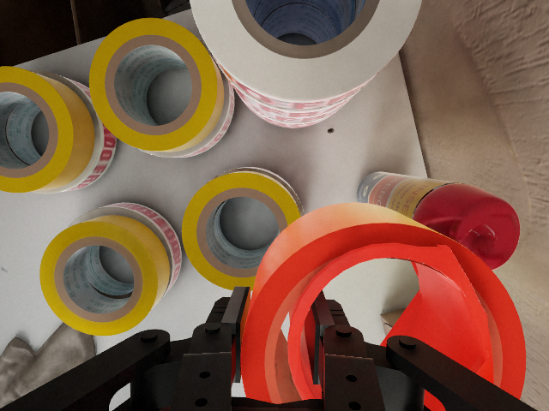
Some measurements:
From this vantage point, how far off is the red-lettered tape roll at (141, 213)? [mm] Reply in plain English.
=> The red-lettered tape roll at (141, 213) has a depth from the camera of 412 mm.
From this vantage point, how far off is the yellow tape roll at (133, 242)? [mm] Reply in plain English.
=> The yellow tape roll at (133, 242) has a depth from the camera of 369 mm.
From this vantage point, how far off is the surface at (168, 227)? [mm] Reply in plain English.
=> The surface at (168, 227) has a depth from the camera of 438 mm.
